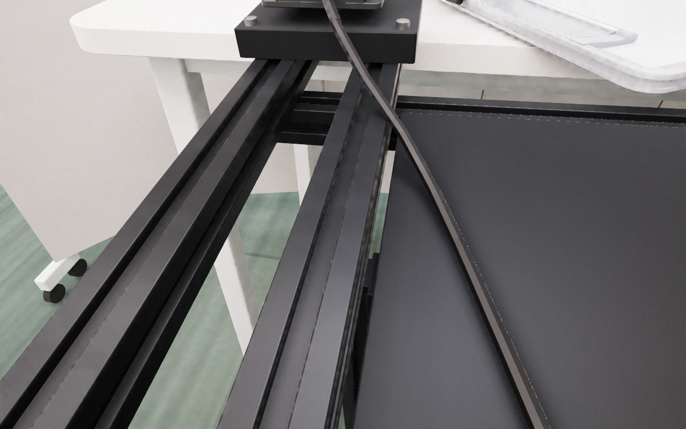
Q1. Quick one: the spot at pixel (455,28) nearer the lens than the cable @ (467,265)? True or false?
A1. false

Q2. What's the distance to the spot at pixel (278,191) from the camera position?
A2. 126.6 centimeters

Q3. The spot at pixel (659,104) and the spot at pixel (556,168): which is further from the camera?
A3. the spot at pixel (659,104)

Q4. Please give distance of the cable @ (467,265) from the spot at pixel (556,168).
A4. 9.7 centimeters

Q5. How far from the camera would you say the spot at pixel (278,369) is?
A5. 13.0 centimeters

Q6. Is the spot at pixel (69,219) farther from the camera than the spot at pixel (334,263), or is it the other way around?
A6. the spot at pixel (69,219)

